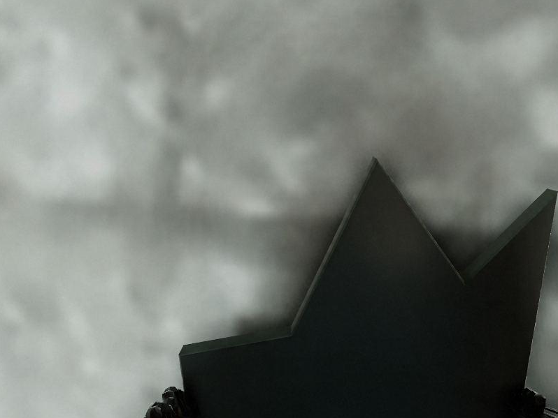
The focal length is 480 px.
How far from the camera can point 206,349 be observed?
0.070 m

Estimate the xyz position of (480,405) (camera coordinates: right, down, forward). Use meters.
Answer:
(0.029, 0.029, 0.069)

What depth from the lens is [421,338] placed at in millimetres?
68

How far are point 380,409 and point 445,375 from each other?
0.011 m

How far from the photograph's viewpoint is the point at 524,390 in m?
0.067

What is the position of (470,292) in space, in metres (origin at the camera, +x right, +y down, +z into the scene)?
(0.027, 0.012, 0.066)

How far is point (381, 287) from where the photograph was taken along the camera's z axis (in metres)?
0.067

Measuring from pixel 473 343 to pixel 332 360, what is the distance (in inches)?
0.79

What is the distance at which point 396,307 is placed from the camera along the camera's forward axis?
6.7 cm

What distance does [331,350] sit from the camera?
0.225 feet

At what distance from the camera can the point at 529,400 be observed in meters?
0.065

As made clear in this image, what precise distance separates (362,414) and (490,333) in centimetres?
2.2

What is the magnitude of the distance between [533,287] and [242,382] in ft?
0.142

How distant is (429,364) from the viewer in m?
0.068

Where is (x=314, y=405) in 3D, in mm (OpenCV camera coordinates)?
(5, 29, 70)

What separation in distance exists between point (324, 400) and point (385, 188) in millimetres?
32

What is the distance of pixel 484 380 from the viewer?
0.068m

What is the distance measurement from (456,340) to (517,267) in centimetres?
1.3
